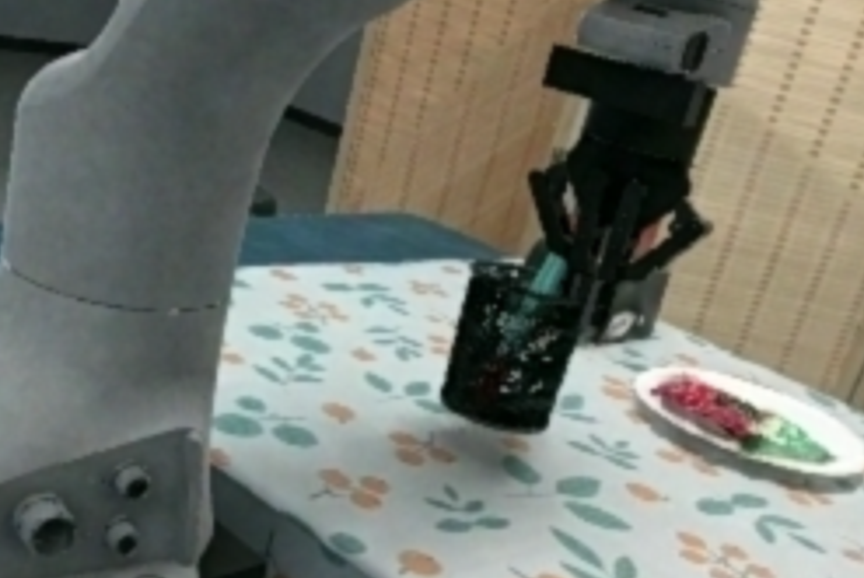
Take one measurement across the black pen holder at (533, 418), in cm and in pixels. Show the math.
True size ~ 8.1 cm
Opposite edges: (455, 334), (569, 361)
Apparent size = sqrt((569 - 455)**2 + (361 - 334)**2) = 117 px
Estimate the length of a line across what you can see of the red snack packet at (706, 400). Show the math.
True size ~ 10.0 cm
Opposite edges: (666, 382), (772, 430)
Apparent size = sqrt((772 - 666)**2 + (430 - 382)**2) = 116 px
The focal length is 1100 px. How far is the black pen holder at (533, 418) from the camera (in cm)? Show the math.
Distance from the camera = focal length * true size / apparent size = 1100 * 8.1 / 117 = 76.2 cm
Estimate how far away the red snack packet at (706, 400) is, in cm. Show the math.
Distance from the camera = focal length * true size / apparent size = 1100 * 10.0 / 116 = 94.8 cm
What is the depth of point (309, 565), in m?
0.65
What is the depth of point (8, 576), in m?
0.50
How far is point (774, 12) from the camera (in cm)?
139.8
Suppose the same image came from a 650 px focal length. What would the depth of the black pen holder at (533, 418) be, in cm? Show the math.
Distance from the camera = focal length * true size / apparent size = 650 * 8.1 / 117 = 45.0 cm
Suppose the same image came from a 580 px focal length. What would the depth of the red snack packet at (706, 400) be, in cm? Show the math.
Distance from the camera = focal length * true size / apparent size = 580 * 10.0 / 116 = 50.0 cm
